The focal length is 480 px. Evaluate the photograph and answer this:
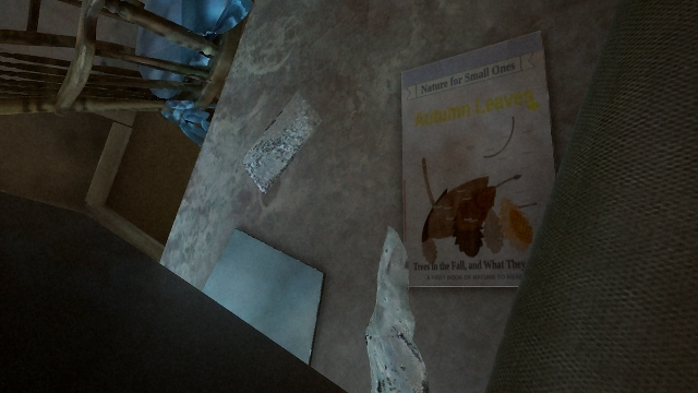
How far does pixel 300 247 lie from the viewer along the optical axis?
0.567 metres

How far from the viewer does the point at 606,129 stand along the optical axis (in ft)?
0.914

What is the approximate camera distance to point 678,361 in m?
0.214

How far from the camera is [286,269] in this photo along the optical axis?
1.861ft

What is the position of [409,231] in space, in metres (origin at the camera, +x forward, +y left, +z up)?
(0.477, -0.060, -0.035)

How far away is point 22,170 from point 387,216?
179.7 cm

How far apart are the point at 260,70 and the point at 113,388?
0.529 metres

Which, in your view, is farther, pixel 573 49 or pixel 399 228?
pixel 399 228

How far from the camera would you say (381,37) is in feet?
1.848

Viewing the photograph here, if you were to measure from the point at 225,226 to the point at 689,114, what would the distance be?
1.797ft

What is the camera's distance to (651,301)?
227 millimetres

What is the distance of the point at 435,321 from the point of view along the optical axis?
1.464ft

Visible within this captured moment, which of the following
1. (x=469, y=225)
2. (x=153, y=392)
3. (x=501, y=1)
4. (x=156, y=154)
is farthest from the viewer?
(x=156, y=154)

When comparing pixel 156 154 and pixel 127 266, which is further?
pixel 156 154

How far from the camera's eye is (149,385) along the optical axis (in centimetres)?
25.5

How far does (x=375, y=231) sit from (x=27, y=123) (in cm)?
176.0

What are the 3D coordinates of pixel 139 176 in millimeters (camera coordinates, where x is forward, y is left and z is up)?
(1895, 834, 80)
